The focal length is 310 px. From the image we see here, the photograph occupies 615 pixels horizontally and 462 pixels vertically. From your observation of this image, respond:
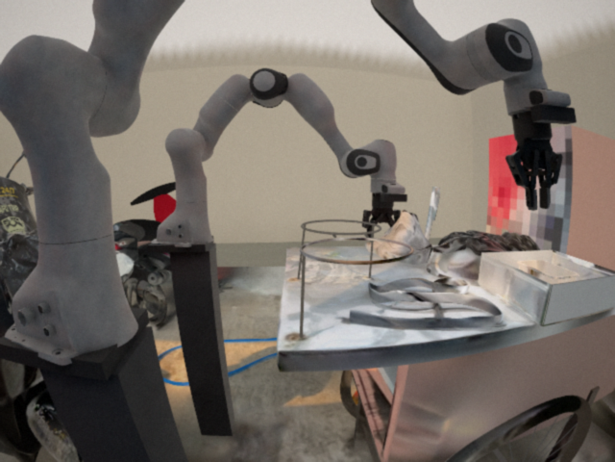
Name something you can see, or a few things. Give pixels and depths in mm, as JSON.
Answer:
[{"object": "wire ring stand", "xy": [374, 239], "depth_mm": 517}, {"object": "black plastic bag", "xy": [460, 238], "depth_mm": 692}, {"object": "box", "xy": [541, 296], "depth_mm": 395}, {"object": "coiled belts", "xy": [447, 285], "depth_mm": 557}]

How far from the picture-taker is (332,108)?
37.18 inches

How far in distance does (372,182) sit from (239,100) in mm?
515

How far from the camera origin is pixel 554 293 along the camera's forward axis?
14.75 inches

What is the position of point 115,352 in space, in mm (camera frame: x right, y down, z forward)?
(-243, 154, 318)

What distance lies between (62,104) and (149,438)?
1.487ft

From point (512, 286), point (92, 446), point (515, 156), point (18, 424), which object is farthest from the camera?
point (18, 424)

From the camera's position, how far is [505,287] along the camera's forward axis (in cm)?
50.2

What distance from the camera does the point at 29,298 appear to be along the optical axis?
0.911 feet

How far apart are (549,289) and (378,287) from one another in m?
0.33

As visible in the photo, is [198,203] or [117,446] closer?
[117,446]

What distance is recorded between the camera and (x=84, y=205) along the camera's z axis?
295 mm

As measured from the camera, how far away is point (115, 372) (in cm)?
30.2

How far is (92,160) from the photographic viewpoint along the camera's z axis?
0.30 meters

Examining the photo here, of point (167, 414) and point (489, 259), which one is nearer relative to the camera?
point (167, 414)

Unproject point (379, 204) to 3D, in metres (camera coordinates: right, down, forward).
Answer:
(0.236, -0.087, 0.998)

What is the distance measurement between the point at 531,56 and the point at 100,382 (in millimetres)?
790

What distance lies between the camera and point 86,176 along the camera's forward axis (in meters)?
0.29
